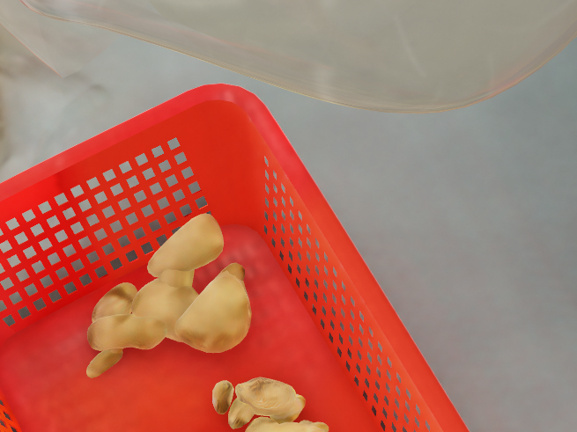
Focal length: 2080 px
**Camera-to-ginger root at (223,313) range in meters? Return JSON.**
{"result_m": 1.13}

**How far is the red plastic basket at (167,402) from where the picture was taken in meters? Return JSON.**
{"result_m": 1.17}

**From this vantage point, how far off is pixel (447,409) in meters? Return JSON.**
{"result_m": 1.04}

